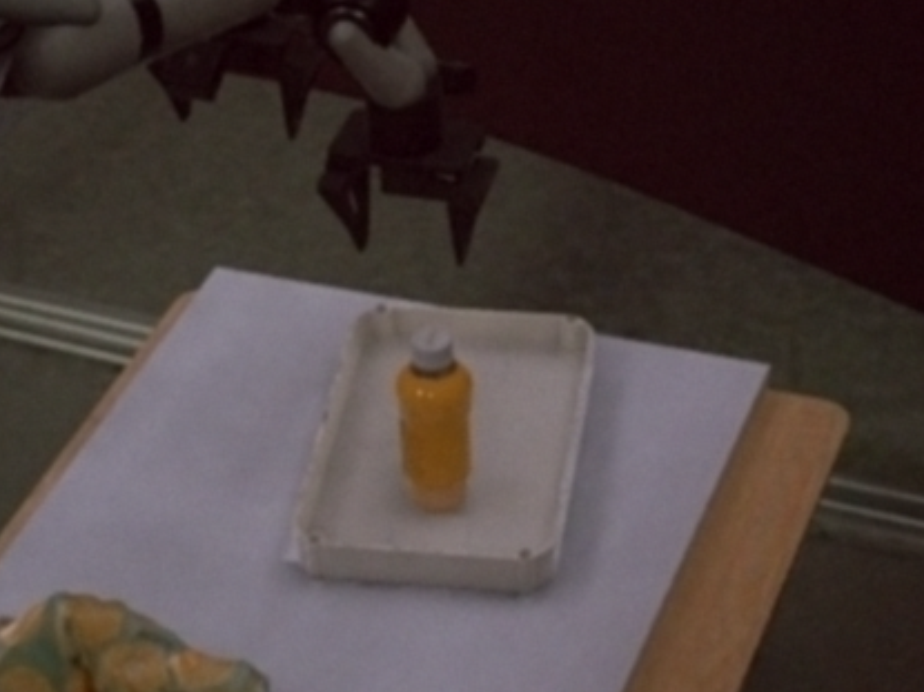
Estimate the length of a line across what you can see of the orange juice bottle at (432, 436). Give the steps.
Real size ≈ 5.4 cm
Edges: (401, 436), (472, 436)
Size in the image = 472 - 401 = 71 px
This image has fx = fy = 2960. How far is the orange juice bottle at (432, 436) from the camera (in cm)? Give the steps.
Depth = focal length × real size / size in the image = 2960 × 5.4 / 71 = 225.1 cm
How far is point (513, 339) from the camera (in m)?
2.478
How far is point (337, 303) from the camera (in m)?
2.563
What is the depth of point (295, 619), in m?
2.225
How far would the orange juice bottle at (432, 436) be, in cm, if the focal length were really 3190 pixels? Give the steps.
Depth = focal length × real size / size in the image = 3190 × 5.4 / 71 = 242.6 cm
